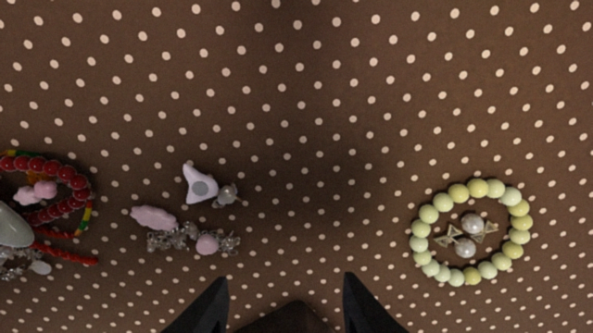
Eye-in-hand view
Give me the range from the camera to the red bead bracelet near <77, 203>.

0.162 metres

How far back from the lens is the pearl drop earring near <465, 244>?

0.182 metres

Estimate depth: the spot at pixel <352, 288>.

0.101 metres

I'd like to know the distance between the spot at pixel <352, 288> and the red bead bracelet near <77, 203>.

0.144 metres

